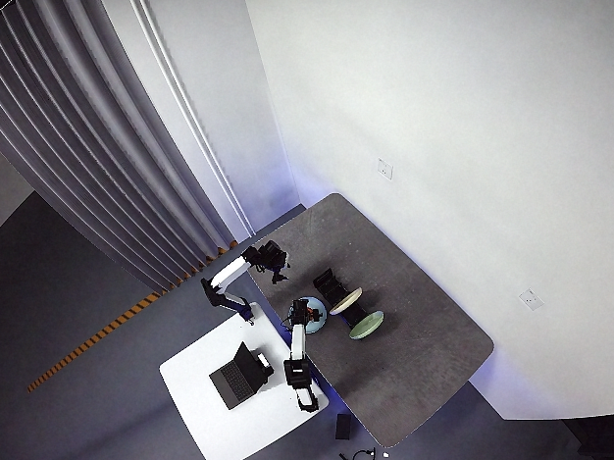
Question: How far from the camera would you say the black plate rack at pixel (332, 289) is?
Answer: The depth is 4.7 feet.

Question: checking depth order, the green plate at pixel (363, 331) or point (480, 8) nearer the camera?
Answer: Point (480, 8) is nearer the lens.

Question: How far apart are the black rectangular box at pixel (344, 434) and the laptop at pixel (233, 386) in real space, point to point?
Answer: 3.1 feet or so.

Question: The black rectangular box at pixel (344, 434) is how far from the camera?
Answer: Around 5.2 feet.

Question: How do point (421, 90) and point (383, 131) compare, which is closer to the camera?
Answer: Point (421, 90) is closer.

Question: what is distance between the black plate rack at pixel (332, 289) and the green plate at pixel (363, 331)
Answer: They're about 0.9 feet apart.

